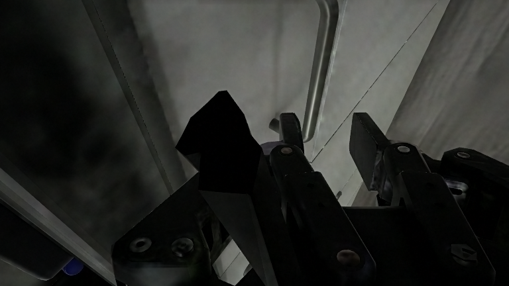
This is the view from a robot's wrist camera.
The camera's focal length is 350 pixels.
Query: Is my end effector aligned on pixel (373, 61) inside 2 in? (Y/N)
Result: N
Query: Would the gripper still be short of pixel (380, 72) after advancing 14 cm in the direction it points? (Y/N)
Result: Y
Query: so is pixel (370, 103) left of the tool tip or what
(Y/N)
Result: N
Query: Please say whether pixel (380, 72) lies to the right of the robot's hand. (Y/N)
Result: Y
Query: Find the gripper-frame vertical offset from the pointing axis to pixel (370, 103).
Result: down: 4.4 in
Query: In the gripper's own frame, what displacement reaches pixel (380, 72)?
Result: right: 5.1 in / down: 2.1 in / forward: 11.8 in
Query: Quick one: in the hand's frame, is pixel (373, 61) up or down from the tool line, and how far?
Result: down: 0.9 in
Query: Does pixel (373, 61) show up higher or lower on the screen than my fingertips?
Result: higher
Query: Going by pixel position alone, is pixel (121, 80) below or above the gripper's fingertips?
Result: above
